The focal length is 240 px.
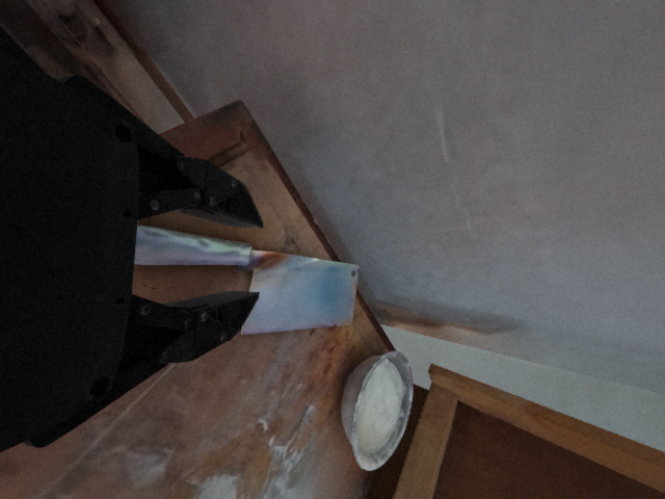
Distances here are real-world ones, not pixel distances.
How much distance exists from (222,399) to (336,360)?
155 mm

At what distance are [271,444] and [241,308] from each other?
0.210 meters

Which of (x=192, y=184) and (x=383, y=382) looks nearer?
(x=192, y=184)

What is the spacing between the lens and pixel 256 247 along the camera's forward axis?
0.846 feet

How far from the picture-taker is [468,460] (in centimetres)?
35.5

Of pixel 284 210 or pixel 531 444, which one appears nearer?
pixel 284 210

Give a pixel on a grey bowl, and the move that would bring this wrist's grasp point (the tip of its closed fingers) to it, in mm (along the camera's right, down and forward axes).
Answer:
[349,408], offset (90, 196, 114)

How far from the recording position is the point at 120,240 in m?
0.065

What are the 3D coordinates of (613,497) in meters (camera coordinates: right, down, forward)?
(0.335, 0.295, 0.283)

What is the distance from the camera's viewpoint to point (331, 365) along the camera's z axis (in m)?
0.332

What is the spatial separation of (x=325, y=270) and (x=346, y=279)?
0.045 meters

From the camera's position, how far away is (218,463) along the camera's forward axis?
228 mm

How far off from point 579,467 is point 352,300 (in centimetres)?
36.0

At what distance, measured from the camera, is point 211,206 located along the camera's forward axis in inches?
4.86

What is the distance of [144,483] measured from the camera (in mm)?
189

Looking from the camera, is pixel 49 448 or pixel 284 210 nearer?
pixel 49 448

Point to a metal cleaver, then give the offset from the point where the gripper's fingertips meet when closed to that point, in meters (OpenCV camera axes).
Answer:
(282,280), offset (0.010, 0.027, 0.080)

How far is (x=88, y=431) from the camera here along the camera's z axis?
0.168 meters

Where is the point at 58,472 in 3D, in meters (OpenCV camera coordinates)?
(-0.183, 0.149, 0.158)
